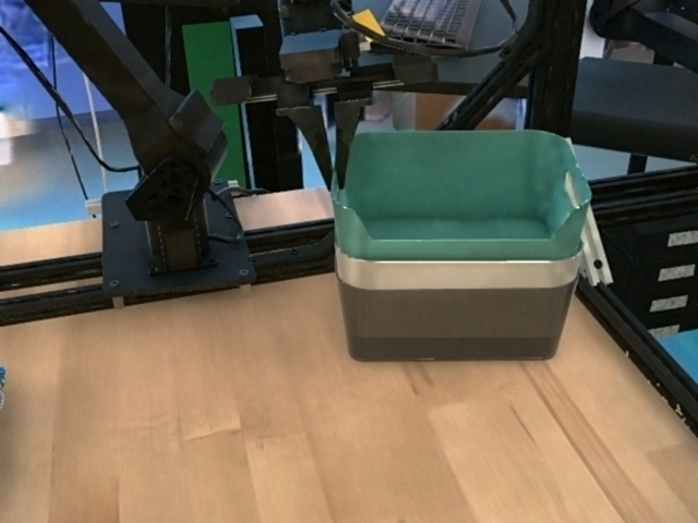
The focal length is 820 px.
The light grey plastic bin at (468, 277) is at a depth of 0.63 m.
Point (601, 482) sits 0.58 m from the camera.
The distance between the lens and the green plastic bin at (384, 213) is 0.75 m.
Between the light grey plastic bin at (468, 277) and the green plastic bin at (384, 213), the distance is 0.14 m.
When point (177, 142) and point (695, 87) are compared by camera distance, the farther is point (695, 87).
